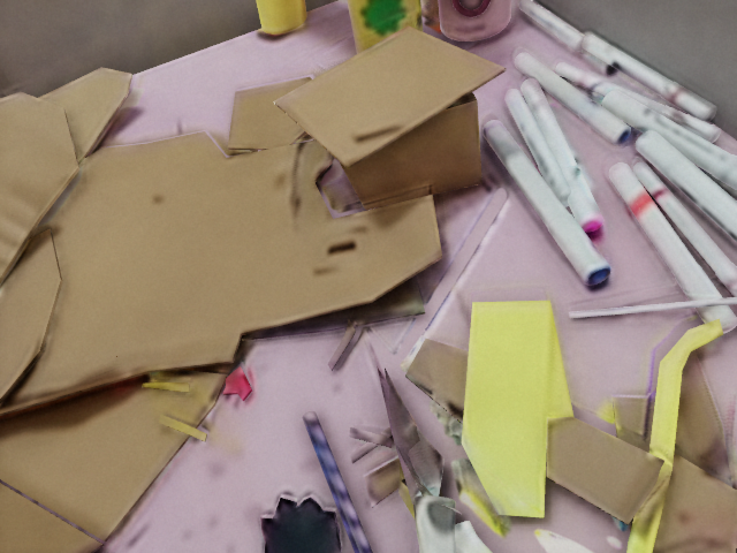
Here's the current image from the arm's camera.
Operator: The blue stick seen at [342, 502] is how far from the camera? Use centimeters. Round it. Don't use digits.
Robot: twenty-seven centimetres
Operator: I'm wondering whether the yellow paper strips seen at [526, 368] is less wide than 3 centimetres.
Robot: no
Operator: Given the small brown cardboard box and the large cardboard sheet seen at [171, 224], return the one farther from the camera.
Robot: the large cardboard sheet
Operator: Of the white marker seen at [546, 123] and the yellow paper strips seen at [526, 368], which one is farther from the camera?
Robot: the white marker
